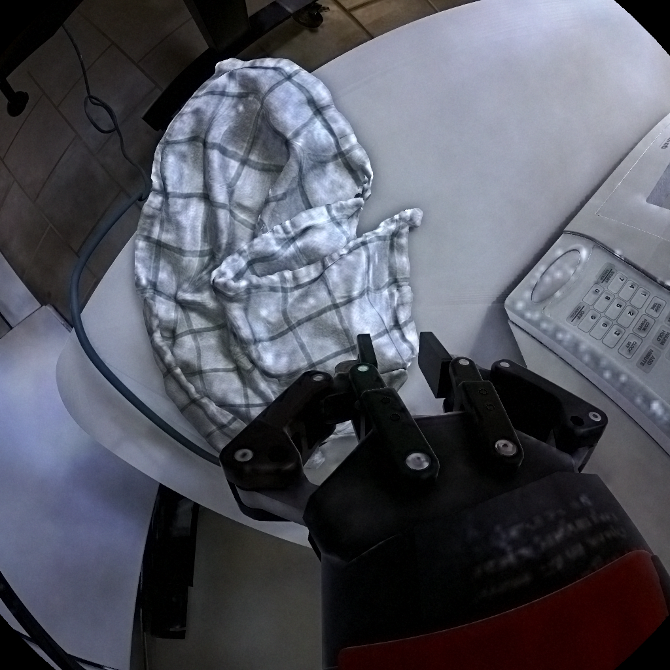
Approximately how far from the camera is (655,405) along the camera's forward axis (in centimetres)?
9.3

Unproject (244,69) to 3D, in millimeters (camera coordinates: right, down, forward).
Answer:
(-59, -173, 136)

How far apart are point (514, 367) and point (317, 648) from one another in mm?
971

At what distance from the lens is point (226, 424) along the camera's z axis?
10.10 inches

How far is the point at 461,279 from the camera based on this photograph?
9.33 inches

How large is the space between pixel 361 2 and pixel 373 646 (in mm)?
1247

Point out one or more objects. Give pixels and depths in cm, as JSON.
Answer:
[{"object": "cable", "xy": [88, 347], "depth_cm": 18.9}]

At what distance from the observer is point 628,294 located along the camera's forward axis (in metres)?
0.14

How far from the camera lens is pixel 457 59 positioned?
148mm

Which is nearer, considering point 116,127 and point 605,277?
point 605,277

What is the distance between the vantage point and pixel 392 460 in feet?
0.24

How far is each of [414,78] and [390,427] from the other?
227mm

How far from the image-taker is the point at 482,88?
0.528ft

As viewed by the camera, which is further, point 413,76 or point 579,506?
point 413,76

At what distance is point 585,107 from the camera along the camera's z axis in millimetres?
167

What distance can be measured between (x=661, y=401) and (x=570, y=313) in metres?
0.10

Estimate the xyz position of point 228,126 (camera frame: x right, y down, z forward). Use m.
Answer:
(-0.069, -0.134, 0.153)
